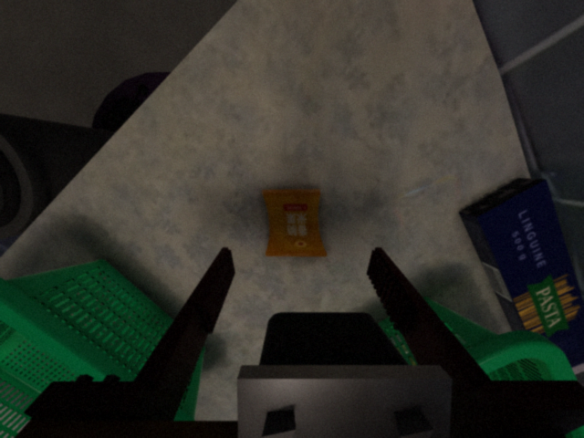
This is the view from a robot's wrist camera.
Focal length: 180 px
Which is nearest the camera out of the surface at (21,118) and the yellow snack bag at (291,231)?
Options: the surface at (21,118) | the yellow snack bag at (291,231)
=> the yellow snack bag at (291,231)
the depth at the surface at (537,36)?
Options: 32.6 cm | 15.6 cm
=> 15.6 cm
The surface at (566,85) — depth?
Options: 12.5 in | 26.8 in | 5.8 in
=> 5.8 in
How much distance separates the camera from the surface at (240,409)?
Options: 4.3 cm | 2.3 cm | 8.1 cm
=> 2.3 cm
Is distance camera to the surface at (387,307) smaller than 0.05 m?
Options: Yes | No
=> No
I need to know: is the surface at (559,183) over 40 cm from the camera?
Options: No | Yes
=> No
